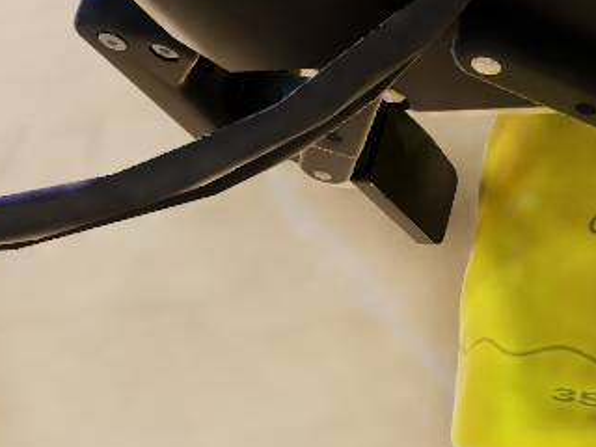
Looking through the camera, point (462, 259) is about 27.2 cm away.
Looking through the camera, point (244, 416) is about 27.8 cm away.
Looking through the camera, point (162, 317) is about 29.4 cm away.
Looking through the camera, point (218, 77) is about 22.0 cm away.
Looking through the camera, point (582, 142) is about 21.7 cm away.
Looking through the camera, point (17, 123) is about 32.6 cm away.
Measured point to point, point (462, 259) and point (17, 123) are 14.6 cm apart.
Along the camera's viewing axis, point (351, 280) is 28.0 cm out.
